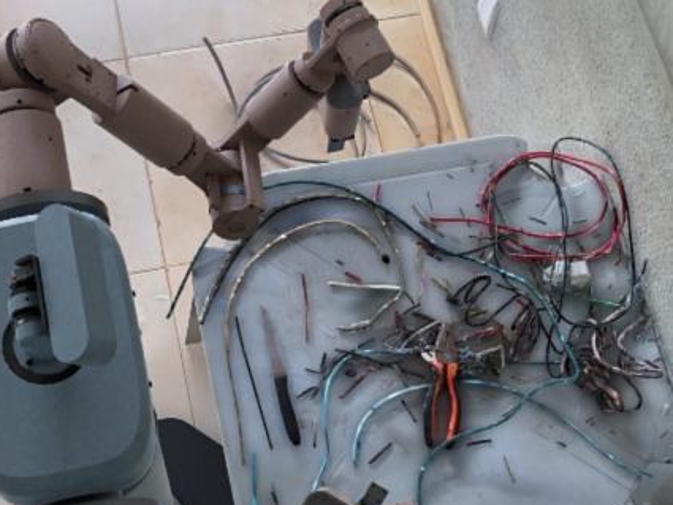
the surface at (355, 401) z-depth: 1.82 m
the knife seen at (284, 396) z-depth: 1.80 m
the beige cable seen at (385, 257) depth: 1.90 m
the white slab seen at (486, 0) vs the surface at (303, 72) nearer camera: The surface at (303, 72)
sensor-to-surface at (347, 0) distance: 1.54 m
